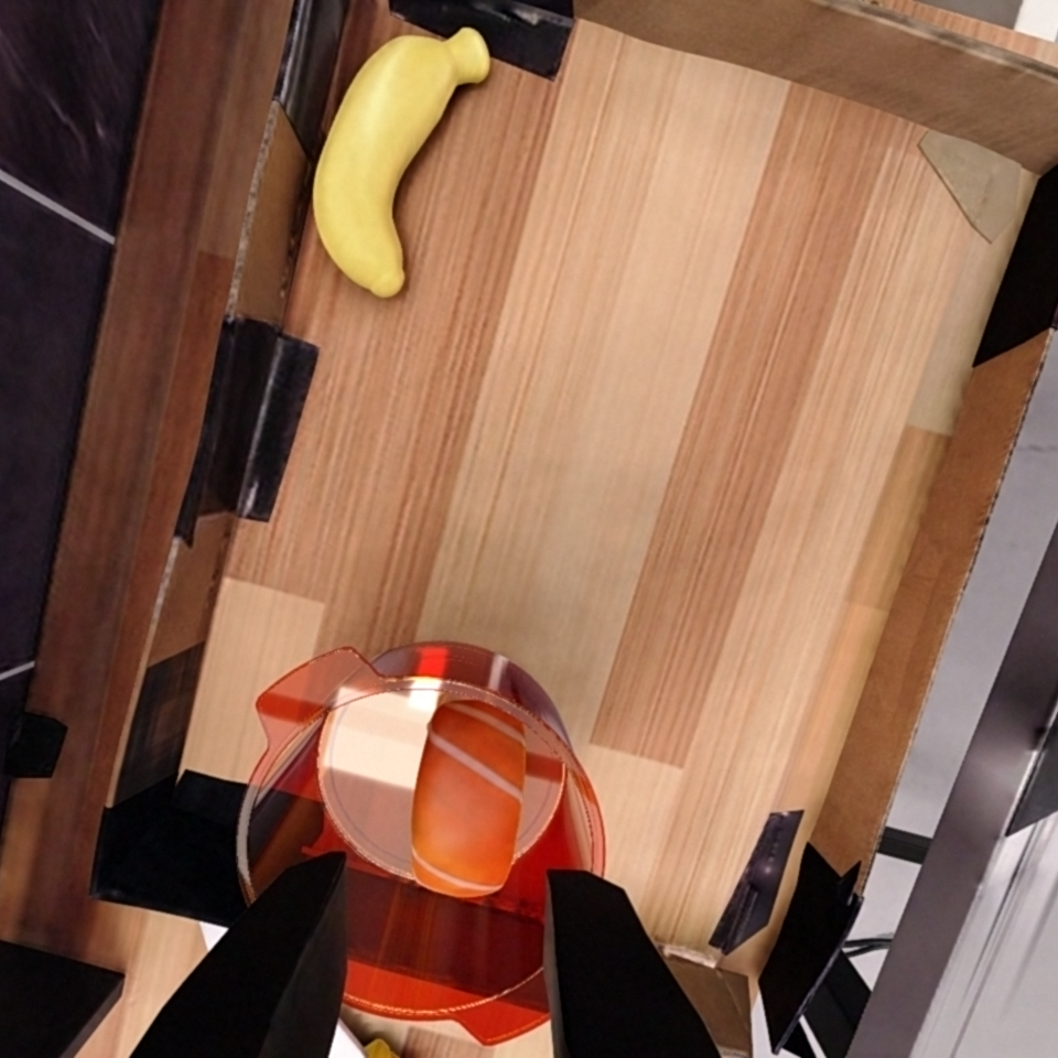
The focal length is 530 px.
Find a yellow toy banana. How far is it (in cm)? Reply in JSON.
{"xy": [375, 125], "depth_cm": 12.6}
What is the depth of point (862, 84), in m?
0.137
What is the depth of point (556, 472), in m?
0.153
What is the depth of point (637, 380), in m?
0.151
